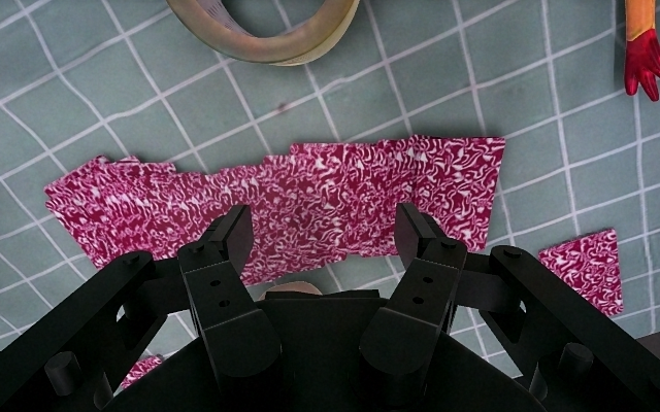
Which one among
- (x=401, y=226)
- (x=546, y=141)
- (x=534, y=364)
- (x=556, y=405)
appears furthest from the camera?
(x=546, y=141)

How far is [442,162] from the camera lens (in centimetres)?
22.0

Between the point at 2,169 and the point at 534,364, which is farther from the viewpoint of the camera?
the point at 2,169

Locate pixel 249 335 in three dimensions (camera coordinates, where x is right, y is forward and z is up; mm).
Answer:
(-15, 62, -25)

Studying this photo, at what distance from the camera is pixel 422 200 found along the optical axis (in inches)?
9.10

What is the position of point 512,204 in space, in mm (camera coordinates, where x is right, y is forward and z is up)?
(136, 243, 1)

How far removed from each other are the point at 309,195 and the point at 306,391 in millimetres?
181

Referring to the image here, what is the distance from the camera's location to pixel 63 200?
0.795ft

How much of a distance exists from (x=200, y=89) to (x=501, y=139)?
20.1 cm

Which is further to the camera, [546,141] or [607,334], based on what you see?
[546,141]

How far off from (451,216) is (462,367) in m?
0.18

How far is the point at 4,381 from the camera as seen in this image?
6.2 cm

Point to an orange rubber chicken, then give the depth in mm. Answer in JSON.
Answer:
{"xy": [639, 59], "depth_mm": 182}

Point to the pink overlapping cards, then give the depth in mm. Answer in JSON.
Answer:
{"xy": [363, 221], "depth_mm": 245}

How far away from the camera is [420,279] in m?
0.08

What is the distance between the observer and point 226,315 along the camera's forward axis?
7.1 cm

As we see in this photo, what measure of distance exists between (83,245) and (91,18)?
0.543 ft

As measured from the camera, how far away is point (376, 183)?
233 millimetres

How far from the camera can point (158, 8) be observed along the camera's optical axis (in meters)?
0.20

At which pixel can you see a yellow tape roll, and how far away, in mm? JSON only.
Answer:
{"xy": [218, 37], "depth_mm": 156}
